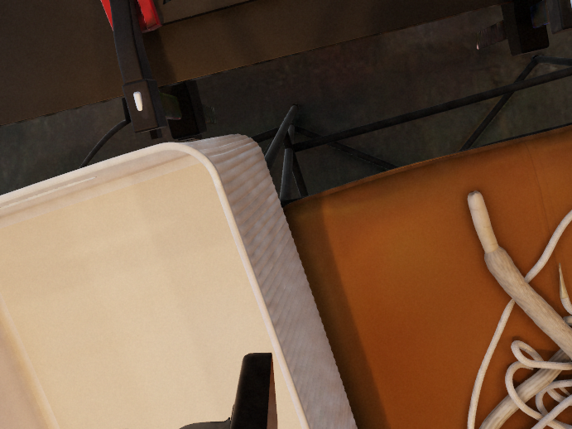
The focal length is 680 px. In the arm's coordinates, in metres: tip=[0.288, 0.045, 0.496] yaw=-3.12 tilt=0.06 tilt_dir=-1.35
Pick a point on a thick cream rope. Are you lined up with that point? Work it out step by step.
Thick cream rope: pixel (512, 279)
Going straight down, the gripper lands at: (359, 184)
Error right in the picture ≈ 0.125 m
Error up in the picture ≈ -0.080 m
Picture right, in the arm's axes = (cos(yaw), sin(yaw)) = (cos(-3.12), sin(-3.12)) = (-1.000, -0.022)
Picture up, in the arm's axes = (-sin(yaw), cos(yaw)) = (0.022, -1.000)
Move = error right × picture right + error up × picture up = 0.125 × (-1.000, -0.022) + (-0.080) × (0.022, -1.000) = (-0.127, 0.077) m
New position = tip + move = (0.288, 0.045) + (-0.127, 0.077) = (0.161, 0.122) m
Distance to move = √((-0.127)² + 0.077²) = 0.149 m
Lined up (within 0.02 m)? 0.149 ≥ 0.02, so no
